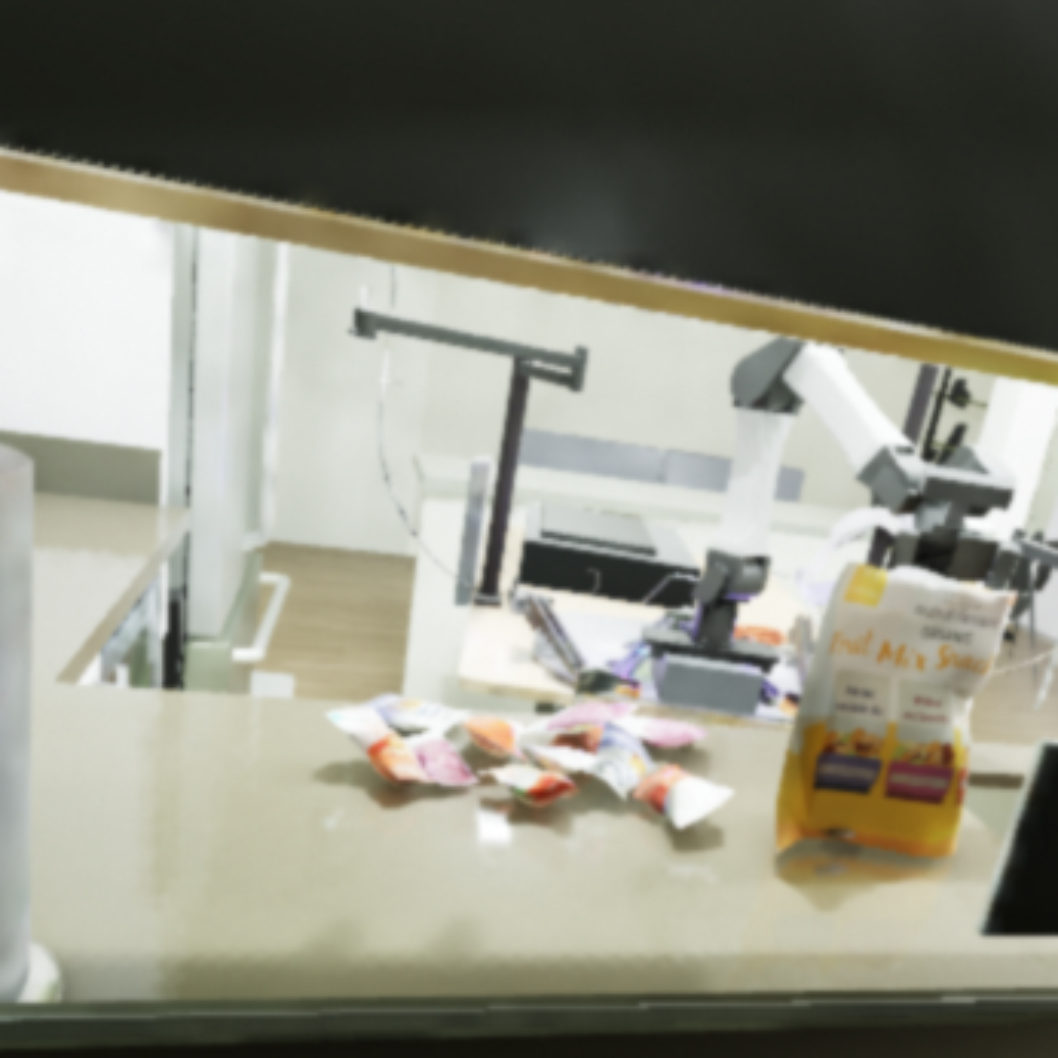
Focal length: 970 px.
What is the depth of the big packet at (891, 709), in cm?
90.5
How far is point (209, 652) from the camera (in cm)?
194.6
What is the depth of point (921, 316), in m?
0.38
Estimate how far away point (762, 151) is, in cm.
34.9
